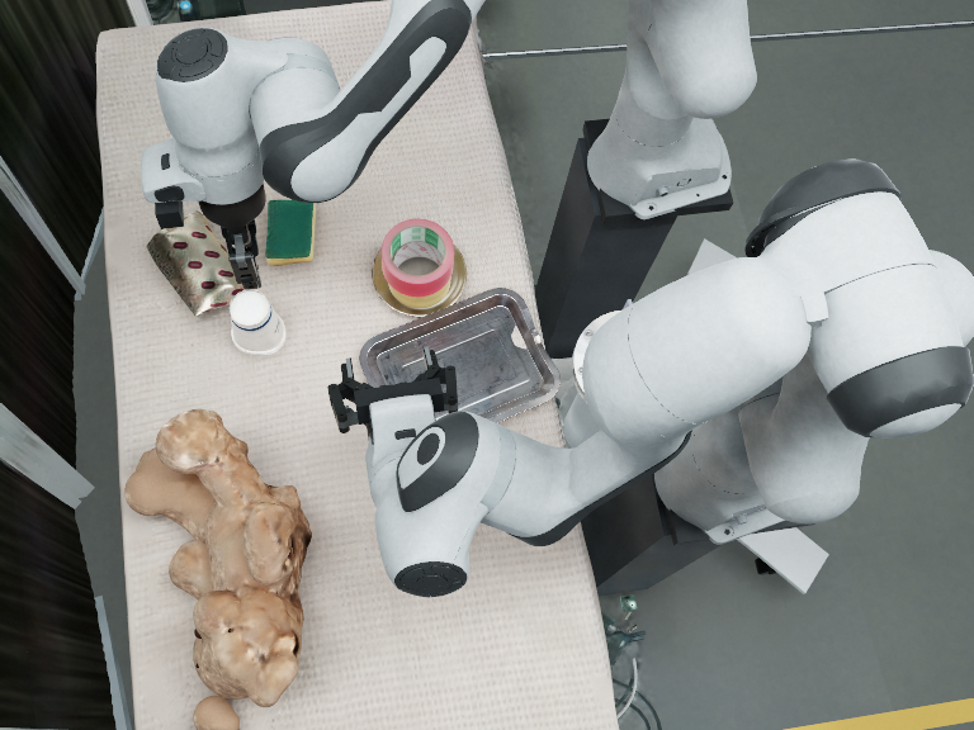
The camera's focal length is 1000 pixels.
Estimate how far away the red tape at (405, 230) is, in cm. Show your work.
Real size: about 11.0 cm
Opposite edges: (417, 217), (417, 296)
Size in pixels = 296 - 217 = 79 px
Depth = focal length * real size / size in pixels = 1000 * 11.0 / 79 = 139.2 cm
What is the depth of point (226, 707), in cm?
121.4
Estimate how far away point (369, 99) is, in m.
0.931
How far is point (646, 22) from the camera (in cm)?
122.8
